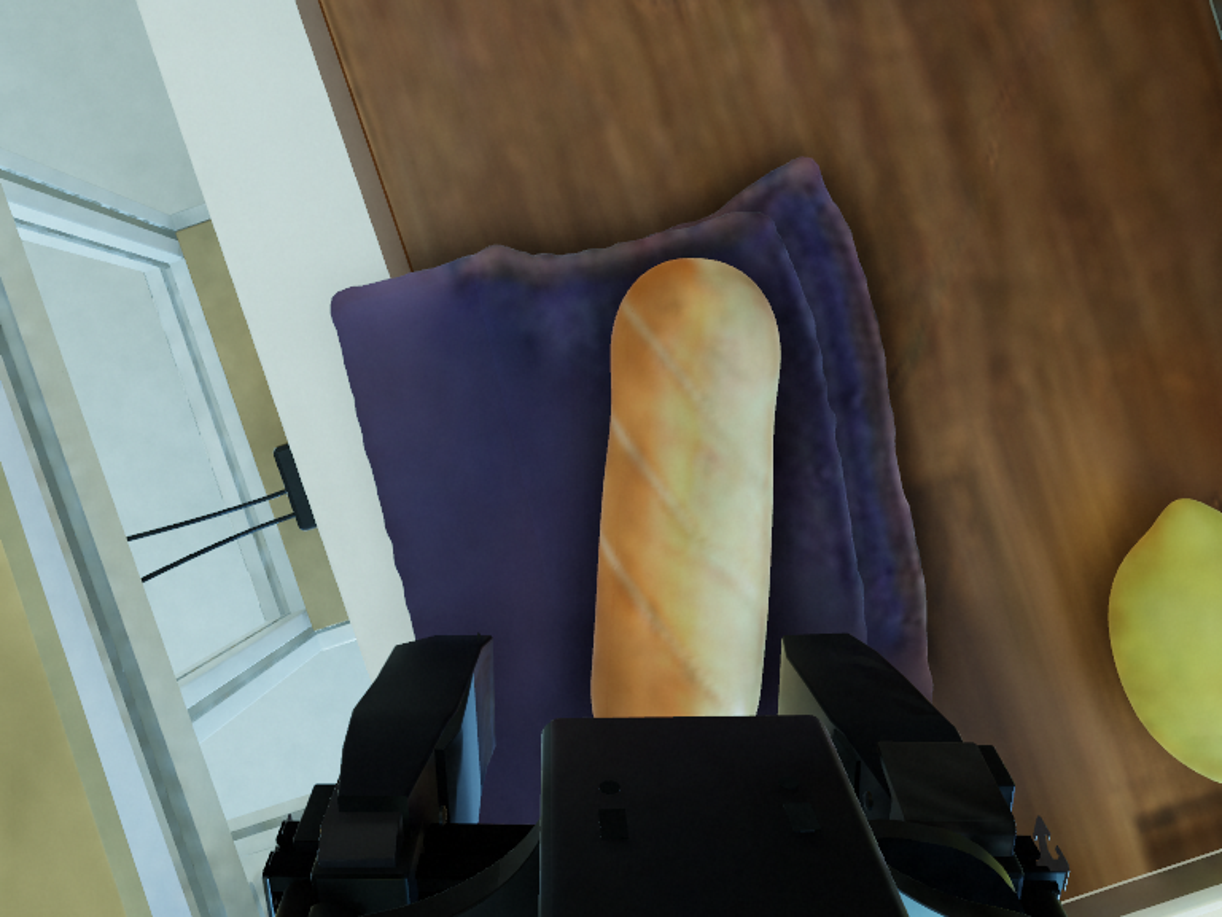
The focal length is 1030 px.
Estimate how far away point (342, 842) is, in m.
0.12
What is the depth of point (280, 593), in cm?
86.4
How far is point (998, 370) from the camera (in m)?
0.22
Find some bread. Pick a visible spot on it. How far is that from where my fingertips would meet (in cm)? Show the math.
Where the fingertips would meet: at (633, 681), depth ≈ 17.7 cm
Bread: at (689, 357), depth ≈ 18.2 cm
Ahead = object depth - fingertip depth = 18.2 - 17.7 = 0.5 cm
Right of the fingertips ≈ 1.0 cm
Down from the fingertips ≈ -5.6 cm
Total distance = √(ahead² + right² + down²) = √(0.5² + 1.0² + (-5.6)²) = 5.7 cm
